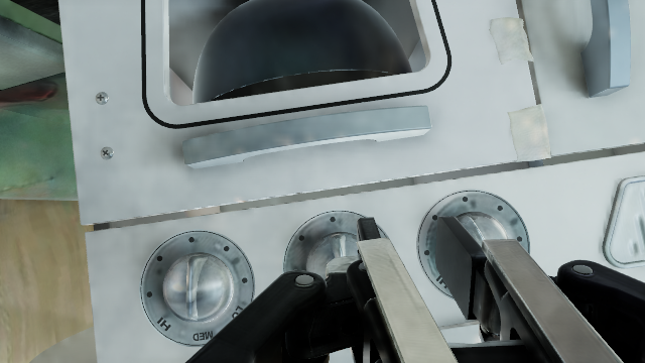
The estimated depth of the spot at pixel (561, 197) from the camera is 23.7 cm.
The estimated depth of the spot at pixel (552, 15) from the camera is 24.7 cm.
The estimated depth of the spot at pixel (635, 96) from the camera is 24.3 cm.
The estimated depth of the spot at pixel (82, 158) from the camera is 23.5 cm.
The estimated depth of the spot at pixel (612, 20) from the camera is 21.9 cm.
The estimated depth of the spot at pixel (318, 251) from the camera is 22.6 cm.
